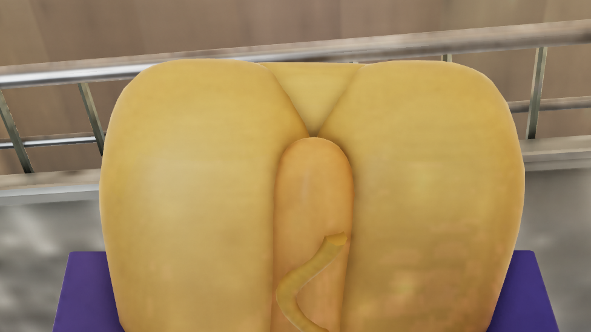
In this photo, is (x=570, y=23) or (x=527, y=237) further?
(x=527, y=237)

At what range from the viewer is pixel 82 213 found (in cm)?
20.9

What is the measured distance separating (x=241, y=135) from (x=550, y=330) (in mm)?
52

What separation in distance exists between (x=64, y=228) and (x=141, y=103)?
5.01 inches

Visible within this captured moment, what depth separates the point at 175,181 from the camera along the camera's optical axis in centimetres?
9.2

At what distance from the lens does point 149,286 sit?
10.2cm

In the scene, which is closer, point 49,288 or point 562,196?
point 562,196

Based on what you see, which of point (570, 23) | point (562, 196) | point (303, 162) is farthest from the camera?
point (562, 196)

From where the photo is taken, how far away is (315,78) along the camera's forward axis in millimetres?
99

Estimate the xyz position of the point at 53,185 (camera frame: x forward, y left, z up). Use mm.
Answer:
(188, 52, -4)

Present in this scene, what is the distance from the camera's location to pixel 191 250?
0.317ft

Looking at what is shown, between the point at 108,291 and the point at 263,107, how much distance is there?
4.1 cm

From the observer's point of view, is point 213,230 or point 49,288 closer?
point 213,230

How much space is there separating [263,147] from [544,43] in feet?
0.34

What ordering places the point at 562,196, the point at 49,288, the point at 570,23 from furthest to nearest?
1. the point at 49,288
2. the point at 562,196
3. the point at 570,23

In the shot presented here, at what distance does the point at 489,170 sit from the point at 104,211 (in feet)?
0.14

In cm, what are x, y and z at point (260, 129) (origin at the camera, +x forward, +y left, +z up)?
(9.2, 0.4, 0.4)

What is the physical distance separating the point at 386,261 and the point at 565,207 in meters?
0.12

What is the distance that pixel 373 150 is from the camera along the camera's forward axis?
9.2cm

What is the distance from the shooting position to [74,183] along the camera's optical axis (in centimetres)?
18.8

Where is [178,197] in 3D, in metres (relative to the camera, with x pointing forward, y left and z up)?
(0.092, 0.012, -0.003)

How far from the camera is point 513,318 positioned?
0.385 feet

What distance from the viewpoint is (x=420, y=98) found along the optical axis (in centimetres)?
9.4
